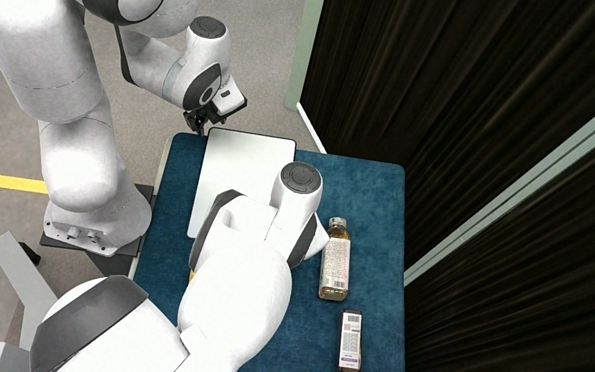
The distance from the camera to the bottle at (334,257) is 104.1cm.
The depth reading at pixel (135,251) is 103.0cm.
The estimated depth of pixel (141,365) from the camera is 39.6cm.
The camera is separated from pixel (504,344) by 90.0cm.
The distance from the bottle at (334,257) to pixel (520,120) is 48.7cm.
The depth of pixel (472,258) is 120.7cm.
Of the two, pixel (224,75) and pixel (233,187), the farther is pixel (233,187).
